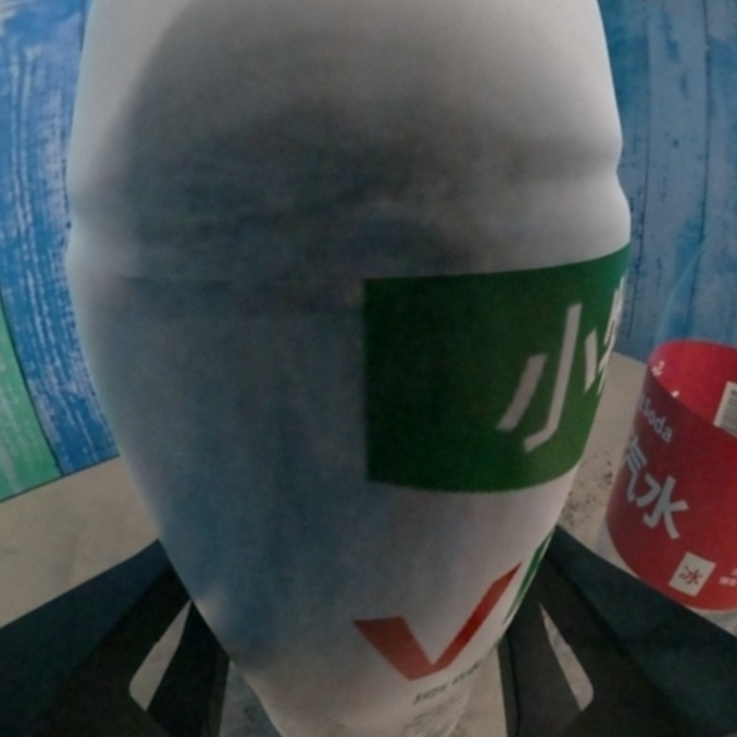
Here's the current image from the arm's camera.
distance from the clear bottle at <677, 520> to the white bottle at <250, 164>: 12.3 centimeters
spatial distance pixel <21, 416> to pixel <302, 727>: 37.1 centimeters
pixel <381, 44>–pixel <152, 702> distance: 10.2 centimeters
pixel <684, 481> to pixel <674, 102> dist: 54.3 centimeters
depth reading for the clear bottle at <677, 520>: 9.3 centimeters
pixel <674, 102> camera depth: 39.0 centimeters
